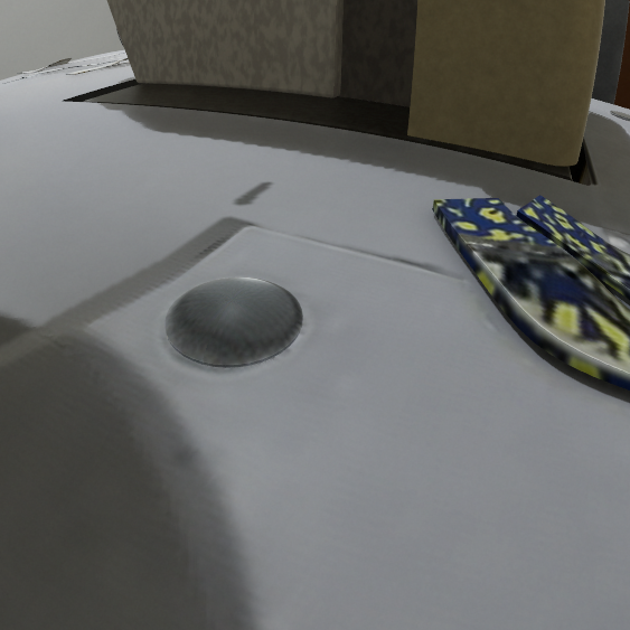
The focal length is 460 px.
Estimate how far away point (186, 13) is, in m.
0.25
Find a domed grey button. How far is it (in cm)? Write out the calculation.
Position in the image: (225, 309)
Edges: (164, 327), (303, 317)
Size in pixels = sqrt((303 - 164)^2 + (327 - 317)^2) = 139 px
Actual size ≈ 2.4 cm
Distance = focal length * actual size / size in pixels = 460 * 2.4 / 139 = 7.9 cm
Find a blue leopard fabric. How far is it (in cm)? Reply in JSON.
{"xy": [530, 262], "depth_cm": 8.7}
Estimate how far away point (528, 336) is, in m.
0.07
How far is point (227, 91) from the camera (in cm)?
26.1
